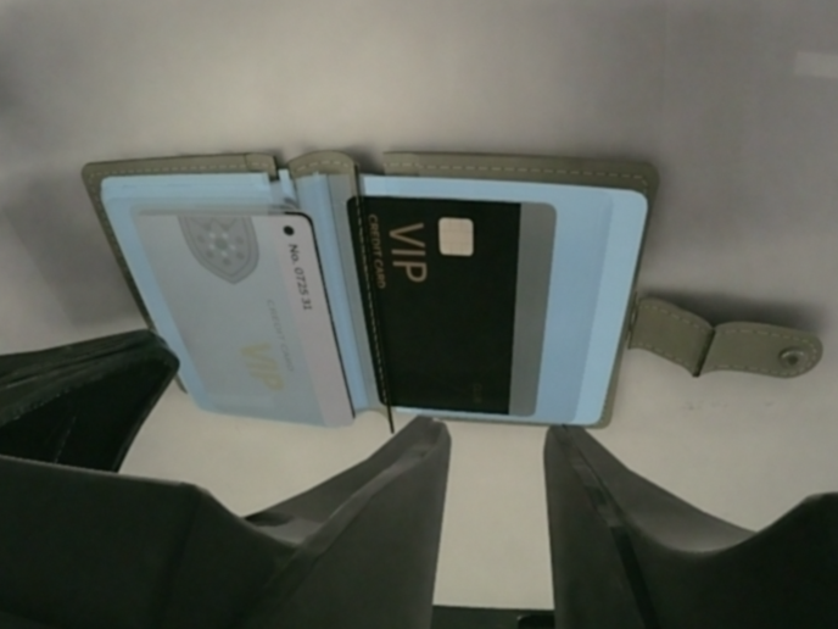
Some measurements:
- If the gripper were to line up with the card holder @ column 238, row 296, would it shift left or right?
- Left
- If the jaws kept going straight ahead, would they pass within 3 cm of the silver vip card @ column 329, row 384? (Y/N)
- N
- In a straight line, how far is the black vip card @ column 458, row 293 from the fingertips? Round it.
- Around 4 cm
